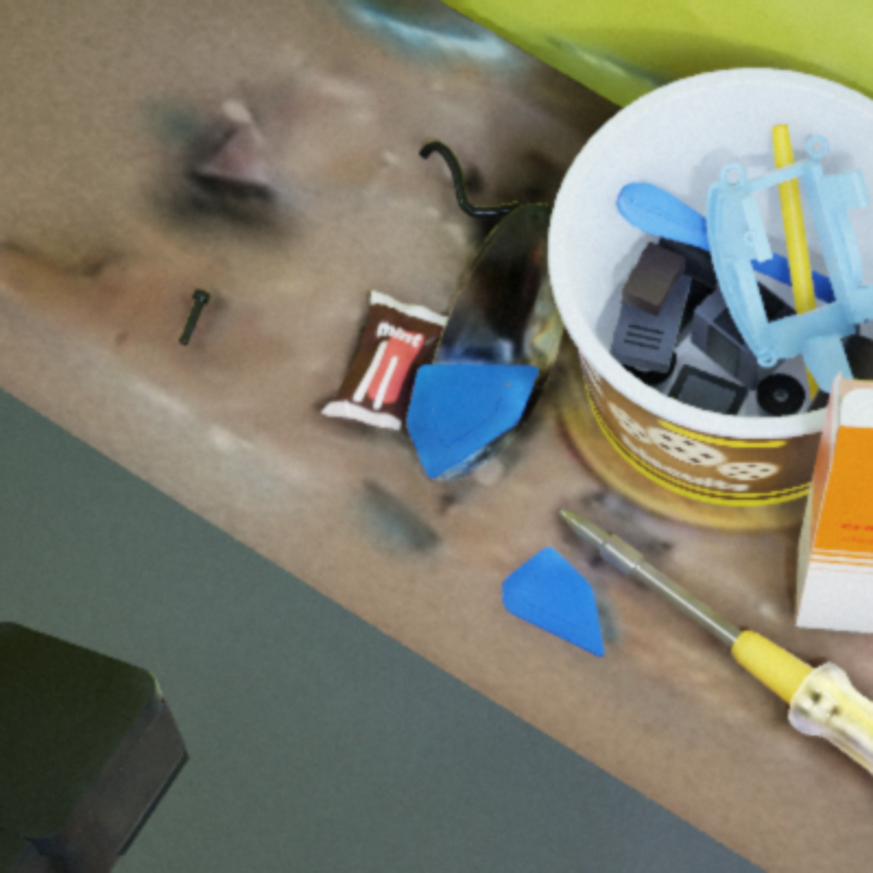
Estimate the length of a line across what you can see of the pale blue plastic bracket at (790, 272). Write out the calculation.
True span ≈ 4.0 cm
Opposite edges: (722, 292), (859, 253)
Span in pixels = √((859 − 722)² + (292 − 253)²) = 142 px
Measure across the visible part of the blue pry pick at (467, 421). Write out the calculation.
True span ≈ 3.1 cm
Opposite edges: (405, 421), (518, 421)
Span in pixels = 518 − 405 = 113 px
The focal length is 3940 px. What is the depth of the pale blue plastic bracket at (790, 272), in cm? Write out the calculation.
Distance = focal length × true span / span in pixels = 3940 × 4.0 / 142 = 111.0 cm
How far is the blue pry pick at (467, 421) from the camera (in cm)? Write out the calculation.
Distance = focal length × true span / span in pixels = 3940 × 3.1 / 113 = 108.1 cm
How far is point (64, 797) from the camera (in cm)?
82.2
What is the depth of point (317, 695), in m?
1.07
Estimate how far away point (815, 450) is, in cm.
106.1
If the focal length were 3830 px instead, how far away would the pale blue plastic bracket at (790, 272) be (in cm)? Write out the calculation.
Distance = focal length × true span / span in pixels = 3830 × 4.0 / 142 = 107.9 cm
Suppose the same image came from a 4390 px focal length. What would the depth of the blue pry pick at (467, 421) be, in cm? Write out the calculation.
Distance = focal length × true span / span in pixels = 4390 × 3.1 / 113 = 120.4 cm
